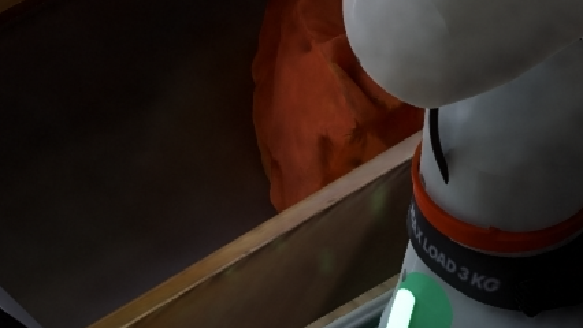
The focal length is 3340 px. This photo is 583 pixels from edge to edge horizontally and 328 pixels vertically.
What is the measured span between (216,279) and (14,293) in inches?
10.75

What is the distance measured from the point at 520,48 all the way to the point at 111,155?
773 millimetres

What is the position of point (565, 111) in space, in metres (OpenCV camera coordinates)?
(0.161, -0.031, 1.956)

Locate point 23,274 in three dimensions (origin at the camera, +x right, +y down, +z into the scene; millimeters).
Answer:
(-199, 82, 2484)

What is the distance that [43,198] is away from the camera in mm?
2538

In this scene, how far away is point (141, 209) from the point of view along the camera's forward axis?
2535mm

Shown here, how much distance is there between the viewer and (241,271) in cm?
226.2

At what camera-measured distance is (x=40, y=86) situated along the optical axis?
2.620m

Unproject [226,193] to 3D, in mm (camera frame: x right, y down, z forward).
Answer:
(-50, 23, 2552)

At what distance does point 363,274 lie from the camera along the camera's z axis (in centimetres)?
237.9

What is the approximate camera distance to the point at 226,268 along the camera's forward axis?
88.42 inches

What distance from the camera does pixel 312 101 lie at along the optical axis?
243.1 cm

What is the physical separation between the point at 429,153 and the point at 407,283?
0.102 metres

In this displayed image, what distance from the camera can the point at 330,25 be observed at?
2499mm

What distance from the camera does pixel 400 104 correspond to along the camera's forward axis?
7.993 ft
